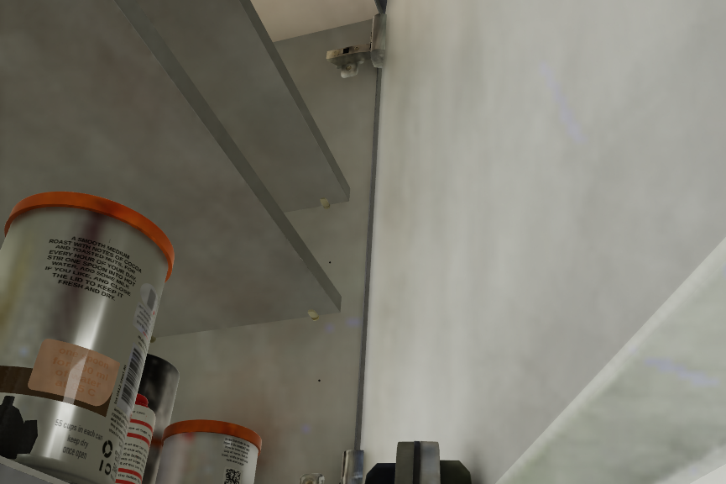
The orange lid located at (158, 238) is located 215 mm from the end effector's fingertips.
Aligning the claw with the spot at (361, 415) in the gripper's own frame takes 56 mm to the left and 199 mm down.
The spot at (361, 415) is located 405 mm from the end effector's fingertips.
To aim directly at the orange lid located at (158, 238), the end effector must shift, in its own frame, up.
